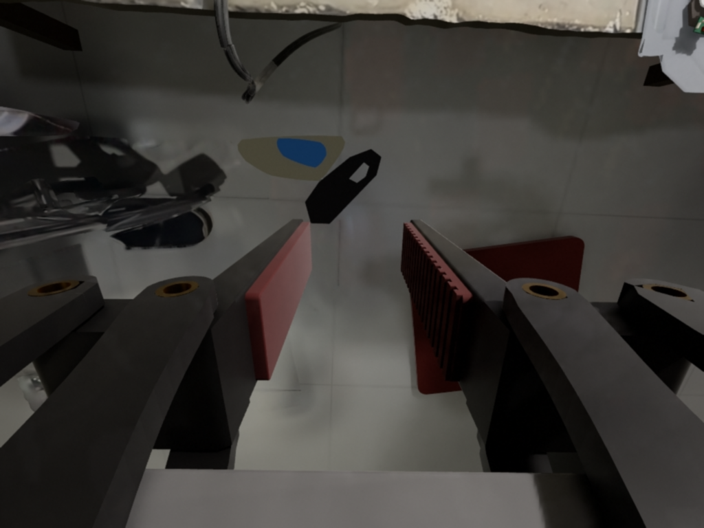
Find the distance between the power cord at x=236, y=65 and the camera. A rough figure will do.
0.22 meters.
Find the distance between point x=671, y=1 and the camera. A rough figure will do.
0.20 meters.
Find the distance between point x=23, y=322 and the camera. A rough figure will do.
0.04 meters.
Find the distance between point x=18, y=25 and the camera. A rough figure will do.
0.53 meters.
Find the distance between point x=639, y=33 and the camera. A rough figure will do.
0.21 meters.
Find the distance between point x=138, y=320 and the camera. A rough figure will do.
0.04 meters.
